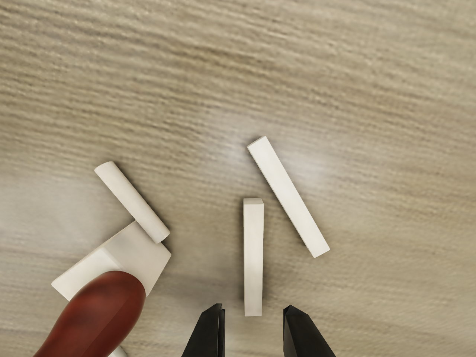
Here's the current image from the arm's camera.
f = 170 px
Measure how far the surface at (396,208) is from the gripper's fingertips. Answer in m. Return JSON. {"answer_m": 0.100}
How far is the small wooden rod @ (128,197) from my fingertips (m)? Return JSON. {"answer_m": 0.090}
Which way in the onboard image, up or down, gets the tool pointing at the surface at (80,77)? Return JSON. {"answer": "up"}
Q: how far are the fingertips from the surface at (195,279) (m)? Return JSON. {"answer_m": 0.040}
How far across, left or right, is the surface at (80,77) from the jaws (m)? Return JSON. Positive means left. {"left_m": 0.083}
